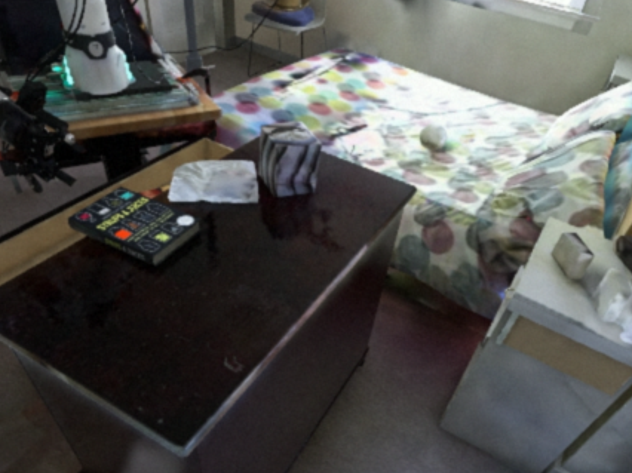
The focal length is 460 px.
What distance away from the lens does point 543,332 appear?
3.747 feet

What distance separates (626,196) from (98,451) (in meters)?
1.810

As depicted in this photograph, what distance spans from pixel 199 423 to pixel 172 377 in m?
0.098

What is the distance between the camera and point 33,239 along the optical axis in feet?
3.513

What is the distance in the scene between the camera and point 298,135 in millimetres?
1141

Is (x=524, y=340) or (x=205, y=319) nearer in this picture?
(x=205, y=319)

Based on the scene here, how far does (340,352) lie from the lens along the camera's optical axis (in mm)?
1286

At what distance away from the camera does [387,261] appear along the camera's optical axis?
4.525ft

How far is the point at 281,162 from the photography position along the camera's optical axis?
3.644 ft

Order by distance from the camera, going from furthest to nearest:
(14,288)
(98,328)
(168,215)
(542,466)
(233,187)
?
(542,466), (233,187), (168,215), (14,288), (98,328)

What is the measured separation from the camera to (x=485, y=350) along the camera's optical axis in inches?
50.03

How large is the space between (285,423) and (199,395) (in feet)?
1.414

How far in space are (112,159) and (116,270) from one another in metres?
0.612

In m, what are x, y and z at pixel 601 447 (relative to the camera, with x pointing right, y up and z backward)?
(0.844, -0.617, -1.237)

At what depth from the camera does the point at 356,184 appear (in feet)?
4.111

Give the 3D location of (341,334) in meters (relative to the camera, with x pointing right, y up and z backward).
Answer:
(0.071, -0.267, -1.218)

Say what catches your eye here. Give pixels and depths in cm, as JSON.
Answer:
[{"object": "striped tissue box", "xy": [294, 146], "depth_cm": 110.2}, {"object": "dark book", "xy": [155, 230], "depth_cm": 96.9}, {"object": "white paper sheet", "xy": [217, 186], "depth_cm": 117.9}]

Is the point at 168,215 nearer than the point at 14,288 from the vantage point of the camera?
No
